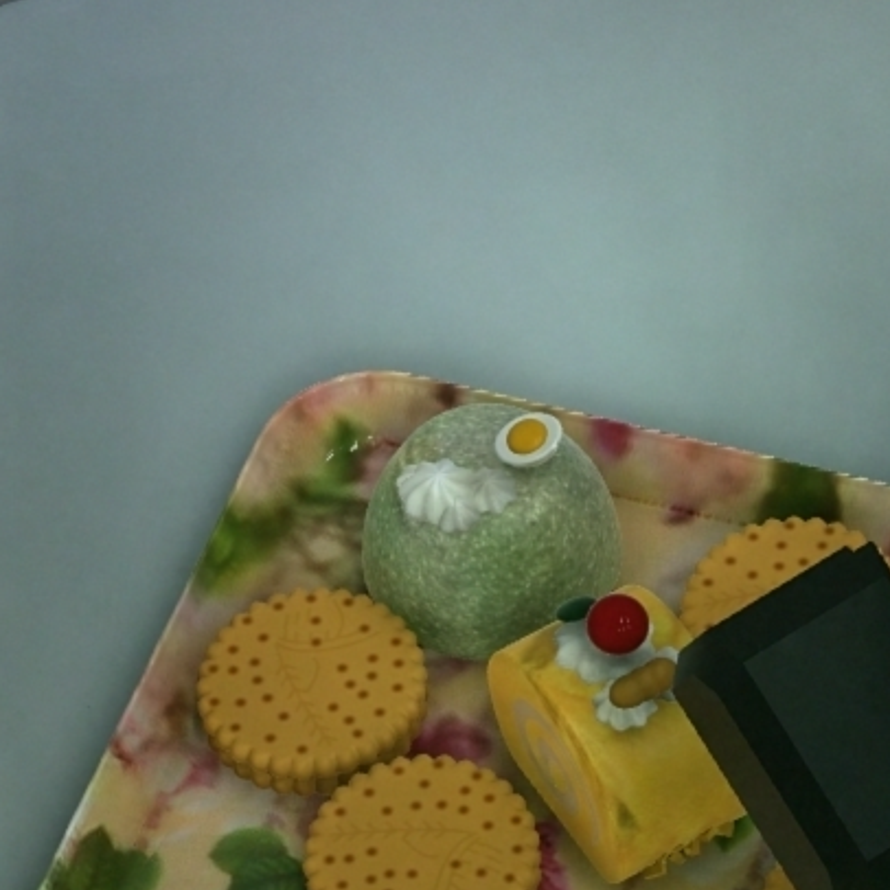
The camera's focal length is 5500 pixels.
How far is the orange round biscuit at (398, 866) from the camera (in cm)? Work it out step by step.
Real size ≈ 4.8 cm
Edge pixels: (307, 883), (539, 841)
Size in pixels = sqrt((539 - 307)^2 + (883 - 841)^2) = 236 px
Distance = focal length * real size / size in pixels = 5500 * 4.8 / 236 = 111.9 cm
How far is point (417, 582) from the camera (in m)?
1.169
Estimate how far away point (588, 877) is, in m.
1.144
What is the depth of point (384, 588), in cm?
117.8
